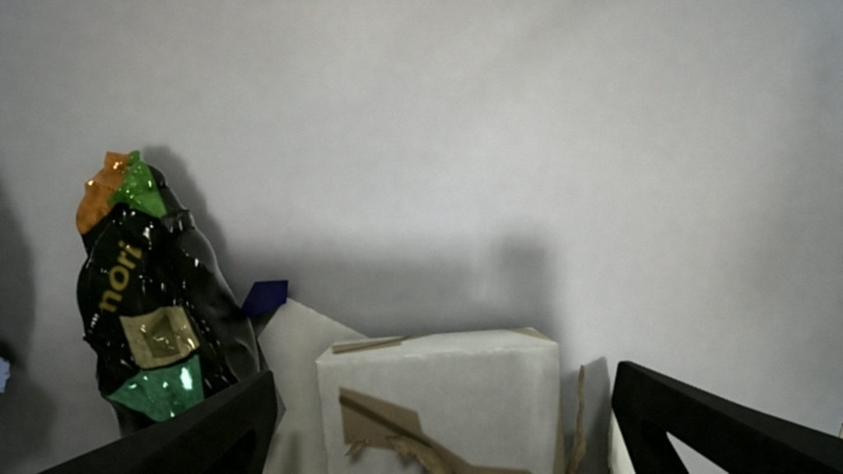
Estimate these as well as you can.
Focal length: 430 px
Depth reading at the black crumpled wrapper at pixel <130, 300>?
About 11.3 cm.
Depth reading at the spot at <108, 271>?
About 11.4 cm.
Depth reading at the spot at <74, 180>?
About 15.2 cm.
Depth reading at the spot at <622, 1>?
About 15.6 cm.
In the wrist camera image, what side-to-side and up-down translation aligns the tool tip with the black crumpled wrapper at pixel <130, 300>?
Left 8.3 cm, then up 2.1 cm.
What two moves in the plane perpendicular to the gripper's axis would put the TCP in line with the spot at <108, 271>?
Left 8.9 cm, then up 2.8 cm.
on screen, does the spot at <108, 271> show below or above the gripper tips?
Above.
